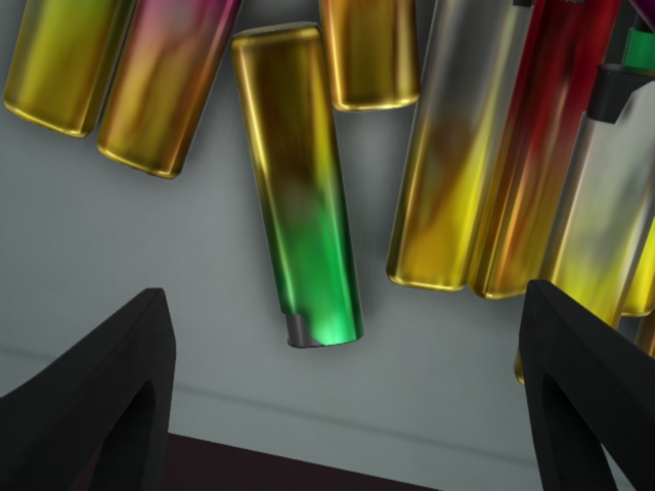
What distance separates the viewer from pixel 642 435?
0.075 metres

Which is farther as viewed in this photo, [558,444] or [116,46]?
[116,46]

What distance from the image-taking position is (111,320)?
0.103 m

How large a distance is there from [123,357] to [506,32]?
0.350ft

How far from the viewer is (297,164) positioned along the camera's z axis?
17.0cm

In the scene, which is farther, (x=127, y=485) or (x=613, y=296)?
(x=613, y=296)

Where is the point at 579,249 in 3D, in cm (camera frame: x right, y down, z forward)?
(5.8, 0.1, 16.8)

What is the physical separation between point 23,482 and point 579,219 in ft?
0.430

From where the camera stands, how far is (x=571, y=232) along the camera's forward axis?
6.56 inches

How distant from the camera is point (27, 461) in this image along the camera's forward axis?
0.071 metres

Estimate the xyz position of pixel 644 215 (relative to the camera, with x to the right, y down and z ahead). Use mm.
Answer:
(70, -7, 163)

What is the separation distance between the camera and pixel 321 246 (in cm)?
17.9

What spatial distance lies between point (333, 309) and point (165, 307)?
0.074 m

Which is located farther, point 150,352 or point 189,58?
point 189,58

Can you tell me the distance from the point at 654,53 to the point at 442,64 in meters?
0.045

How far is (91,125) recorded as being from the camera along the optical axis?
0.556 feet

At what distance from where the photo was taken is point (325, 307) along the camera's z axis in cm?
18.6
